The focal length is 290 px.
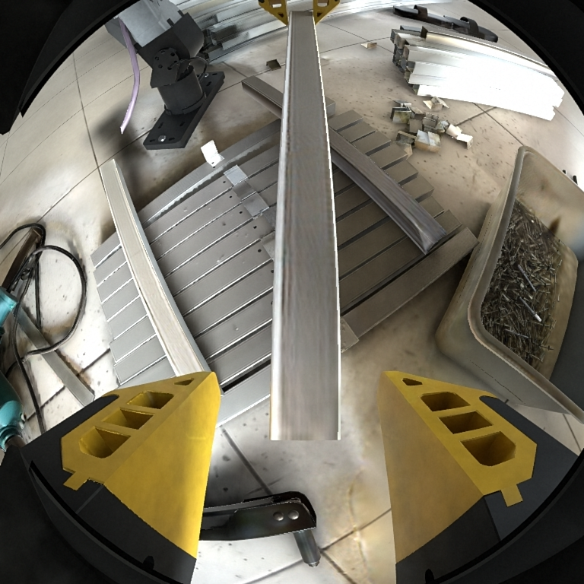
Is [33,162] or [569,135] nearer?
[569,135]

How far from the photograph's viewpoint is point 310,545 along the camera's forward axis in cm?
18.8

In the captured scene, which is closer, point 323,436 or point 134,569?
point 134,569

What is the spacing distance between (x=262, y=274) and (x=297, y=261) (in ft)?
0.540

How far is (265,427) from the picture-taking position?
0.246 m

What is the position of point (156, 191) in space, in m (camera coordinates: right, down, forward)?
(-0.181, -0.135, 0.341)

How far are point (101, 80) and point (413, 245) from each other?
84.2 centimetres

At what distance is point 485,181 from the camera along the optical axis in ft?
1.032

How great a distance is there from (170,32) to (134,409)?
395mm

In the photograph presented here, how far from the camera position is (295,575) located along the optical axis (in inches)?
7.55

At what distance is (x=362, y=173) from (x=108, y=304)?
302 millimetres

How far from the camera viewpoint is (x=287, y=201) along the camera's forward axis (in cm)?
11.3

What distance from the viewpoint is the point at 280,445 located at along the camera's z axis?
0.787 feet

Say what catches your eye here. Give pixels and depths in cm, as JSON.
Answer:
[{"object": "tube", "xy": [300, 404], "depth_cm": 9.0}, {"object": "metal bar", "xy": [395, 256], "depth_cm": 26.4}, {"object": "black drill cord", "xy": [75, 323], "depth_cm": 28.4}]

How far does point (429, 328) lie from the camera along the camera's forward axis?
10.35 inches

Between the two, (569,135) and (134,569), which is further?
(569,135)

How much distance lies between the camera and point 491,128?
0.349 meters

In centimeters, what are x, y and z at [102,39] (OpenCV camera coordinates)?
(-78.4, -104.2, 67.7)
